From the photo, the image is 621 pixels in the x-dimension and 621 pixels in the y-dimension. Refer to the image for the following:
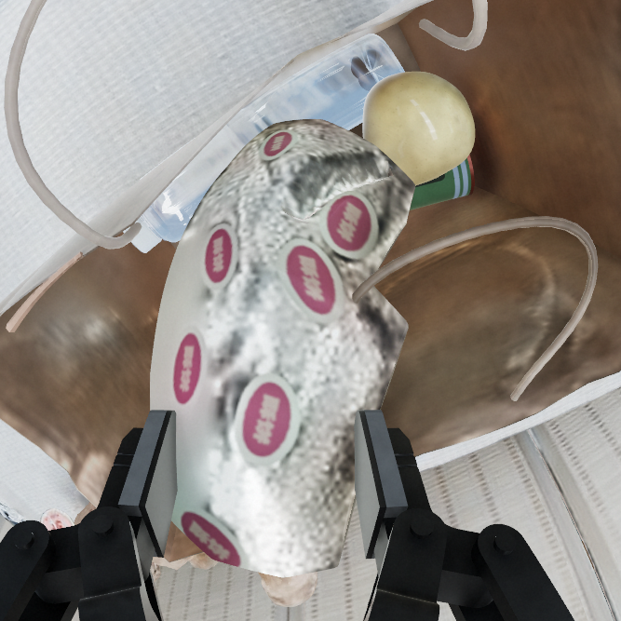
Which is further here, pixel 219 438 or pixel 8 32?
pixel 8 32

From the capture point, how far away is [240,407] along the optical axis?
0.378 ft

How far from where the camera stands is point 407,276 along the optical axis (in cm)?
29.1

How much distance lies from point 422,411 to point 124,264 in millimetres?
232

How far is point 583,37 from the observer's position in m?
0.122

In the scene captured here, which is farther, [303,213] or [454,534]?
[303,213]

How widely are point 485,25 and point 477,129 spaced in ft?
0.777

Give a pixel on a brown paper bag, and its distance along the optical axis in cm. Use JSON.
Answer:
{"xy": [596, 184], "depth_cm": 17.5}

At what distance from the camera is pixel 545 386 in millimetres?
152

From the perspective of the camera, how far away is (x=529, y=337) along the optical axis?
0.179 meters

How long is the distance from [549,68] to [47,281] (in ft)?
0.705

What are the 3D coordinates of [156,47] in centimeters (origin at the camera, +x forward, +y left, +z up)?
(31.9, 12.4, 23.0)

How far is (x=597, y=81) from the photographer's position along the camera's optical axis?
0.428ft

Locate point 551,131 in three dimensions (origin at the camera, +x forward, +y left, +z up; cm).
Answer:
(19.2, -12.2, 9.5)

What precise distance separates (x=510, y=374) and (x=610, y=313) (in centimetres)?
5.3

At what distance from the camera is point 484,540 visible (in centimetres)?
8.0

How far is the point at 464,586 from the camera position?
79 millimetres

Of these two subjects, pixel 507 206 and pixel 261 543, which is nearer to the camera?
pixel 261 543
